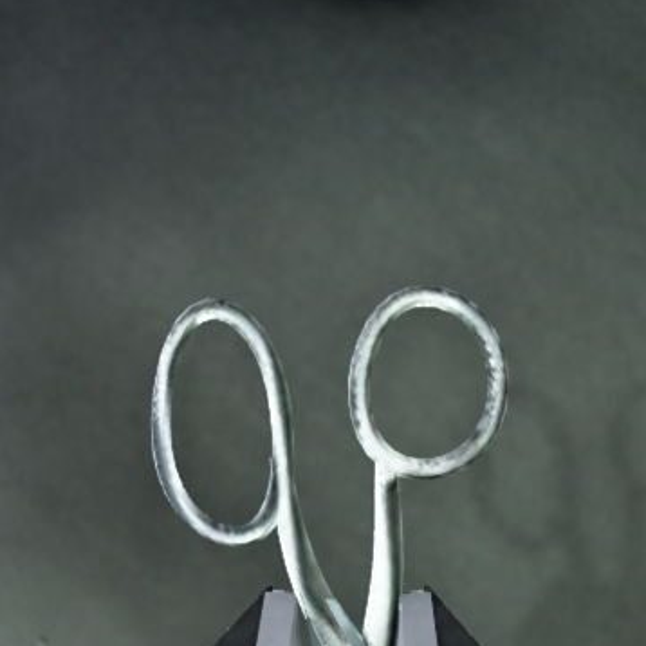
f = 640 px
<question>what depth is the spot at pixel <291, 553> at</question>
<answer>119 mm</answer>
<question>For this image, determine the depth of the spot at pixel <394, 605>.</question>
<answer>115 mm</answer>
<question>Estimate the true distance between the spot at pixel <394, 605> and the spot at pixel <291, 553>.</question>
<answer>23 mm</answer>
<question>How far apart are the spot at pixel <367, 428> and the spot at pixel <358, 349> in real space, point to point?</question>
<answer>15 mm</answer>
